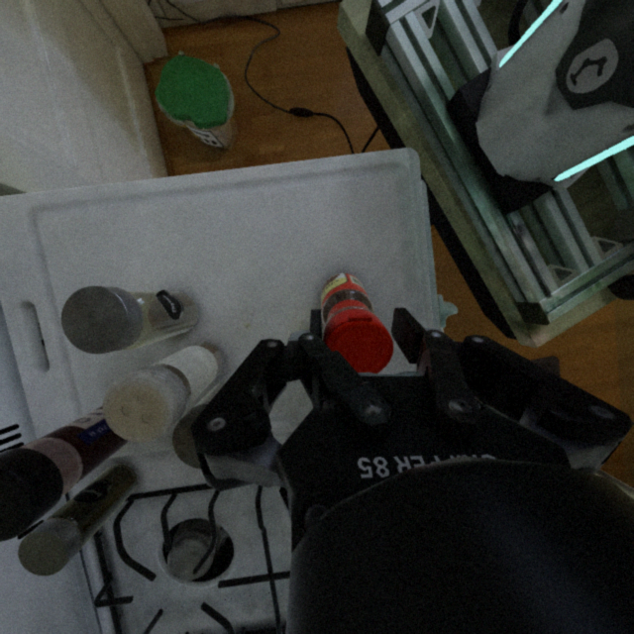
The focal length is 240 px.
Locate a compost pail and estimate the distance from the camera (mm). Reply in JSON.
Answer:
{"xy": [200, 84], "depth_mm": 885}

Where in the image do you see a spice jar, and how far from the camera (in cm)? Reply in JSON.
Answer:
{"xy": [116, 488], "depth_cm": 27.4}

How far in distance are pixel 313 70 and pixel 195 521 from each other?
1677 millimetres

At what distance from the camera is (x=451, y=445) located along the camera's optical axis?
0.069 meters

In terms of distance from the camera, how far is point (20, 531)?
0.467ft

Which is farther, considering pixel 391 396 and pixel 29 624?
pixel 29 624

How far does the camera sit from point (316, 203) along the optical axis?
0.245m

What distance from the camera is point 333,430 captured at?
74 millimetres

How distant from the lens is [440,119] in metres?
0.317

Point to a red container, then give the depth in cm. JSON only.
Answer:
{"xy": [351, 293], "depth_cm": 18.7}

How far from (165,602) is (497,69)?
85.3 centimetres

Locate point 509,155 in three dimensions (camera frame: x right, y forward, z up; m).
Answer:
(0.231, 0.283, 0.194)

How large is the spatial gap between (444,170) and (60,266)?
50.0cm

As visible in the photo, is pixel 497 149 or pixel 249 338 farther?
pixel 497 149

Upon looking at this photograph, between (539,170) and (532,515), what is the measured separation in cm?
40.8

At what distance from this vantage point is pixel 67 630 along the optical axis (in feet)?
0.950

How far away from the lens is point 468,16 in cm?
30.9

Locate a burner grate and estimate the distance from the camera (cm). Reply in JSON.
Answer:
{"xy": [263, 579], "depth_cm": 29.4}

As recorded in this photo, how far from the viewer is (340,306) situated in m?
0.176

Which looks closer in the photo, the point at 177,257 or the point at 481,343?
the point at 481,343

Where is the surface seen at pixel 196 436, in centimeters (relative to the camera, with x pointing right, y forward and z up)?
(-3.6, 7.0, -3.6)
